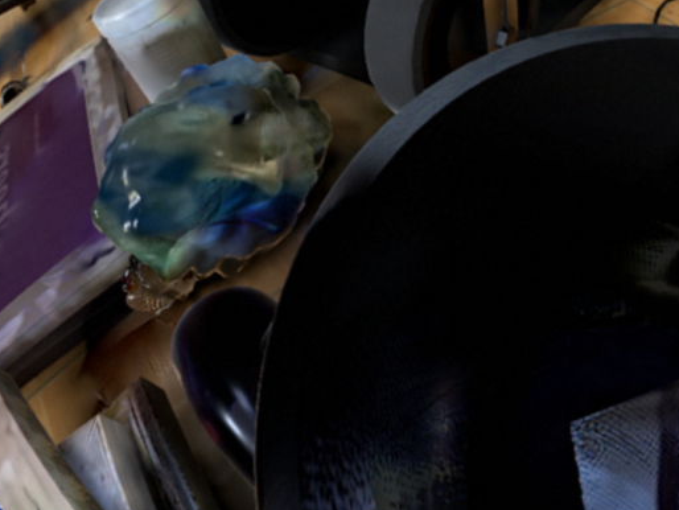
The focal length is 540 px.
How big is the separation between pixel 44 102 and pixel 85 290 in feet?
1.28

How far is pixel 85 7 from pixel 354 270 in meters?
1.14

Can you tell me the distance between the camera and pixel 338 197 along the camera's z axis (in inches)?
5.32

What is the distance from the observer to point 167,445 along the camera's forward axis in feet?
1.06

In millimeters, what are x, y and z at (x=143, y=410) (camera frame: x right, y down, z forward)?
(-137, 103, 342)

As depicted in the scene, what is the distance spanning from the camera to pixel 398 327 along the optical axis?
165 millimetres

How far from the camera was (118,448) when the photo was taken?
30.8 cm

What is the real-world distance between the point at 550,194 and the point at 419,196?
0.232ft

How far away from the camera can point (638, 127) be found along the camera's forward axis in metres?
0.17

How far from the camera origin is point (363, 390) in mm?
144

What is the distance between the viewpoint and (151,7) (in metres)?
0.40

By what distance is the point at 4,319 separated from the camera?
46.7 centimetres

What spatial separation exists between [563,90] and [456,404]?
0.15 metres

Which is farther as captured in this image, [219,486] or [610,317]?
[219,486]

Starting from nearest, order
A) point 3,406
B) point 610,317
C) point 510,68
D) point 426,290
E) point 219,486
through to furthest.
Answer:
1. point 510,68
2. point 426,290
3. point 610,317
4. point 3,406
5. point 219,486

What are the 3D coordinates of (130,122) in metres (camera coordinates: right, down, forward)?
(-0.145, -0.097, 0.351)

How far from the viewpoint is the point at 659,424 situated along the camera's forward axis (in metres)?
0.14

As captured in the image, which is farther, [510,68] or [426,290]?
[426,290]

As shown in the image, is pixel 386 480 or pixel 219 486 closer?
pixel 386 480

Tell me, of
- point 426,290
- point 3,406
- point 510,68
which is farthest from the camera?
point 3,406

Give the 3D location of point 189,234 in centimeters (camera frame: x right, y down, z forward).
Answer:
(-11.3, -1.7, 39.7)

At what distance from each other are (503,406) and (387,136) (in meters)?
0.14

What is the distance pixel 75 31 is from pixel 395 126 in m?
1.02
